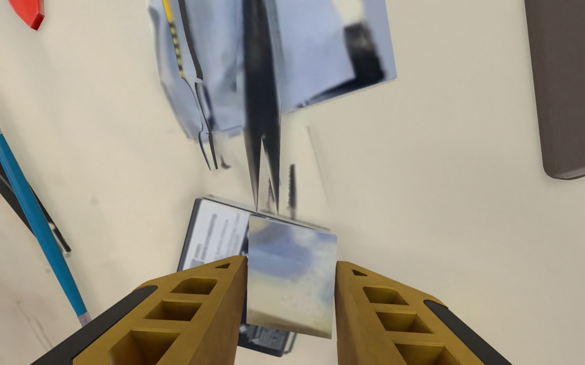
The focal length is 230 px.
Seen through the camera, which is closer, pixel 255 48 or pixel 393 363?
pixel 393 363

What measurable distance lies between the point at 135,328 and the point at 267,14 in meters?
0.120

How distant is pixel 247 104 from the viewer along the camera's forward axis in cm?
10.5

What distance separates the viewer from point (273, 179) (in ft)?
0.359

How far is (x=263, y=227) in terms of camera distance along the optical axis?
0.093 metres

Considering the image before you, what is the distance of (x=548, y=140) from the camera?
108 mm

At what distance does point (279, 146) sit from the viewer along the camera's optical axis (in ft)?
0.352

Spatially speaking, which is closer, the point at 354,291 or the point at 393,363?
the point at 393,363

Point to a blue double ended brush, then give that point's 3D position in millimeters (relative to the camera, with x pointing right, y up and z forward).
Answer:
(36, 211), at (-126, -14, 111)

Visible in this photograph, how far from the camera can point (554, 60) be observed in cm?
10.0

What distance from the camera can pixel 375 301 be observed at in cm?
7.4

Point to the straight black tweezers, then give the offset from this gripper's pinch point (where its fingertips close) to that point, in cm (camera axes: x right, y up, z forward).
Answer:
[260, 87], offset (-1.4, 7.9, 0.9)

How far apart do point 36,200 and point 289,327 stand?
137 millimetres

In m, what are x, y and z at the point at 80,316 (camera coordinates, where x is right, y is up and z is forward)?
(-0.109, -0.069, 0.117)

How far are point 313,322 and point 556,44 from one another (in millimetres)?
160

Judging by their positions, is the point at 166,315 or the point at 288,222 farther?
the point at 288,222

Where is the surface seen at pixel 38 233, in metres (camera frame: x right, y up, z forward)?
(-0.124, -0.025, 0.111)

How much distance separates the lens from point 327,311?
9.2 centimetres

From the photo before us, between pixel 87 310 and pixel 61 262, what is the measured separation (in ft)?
0.096
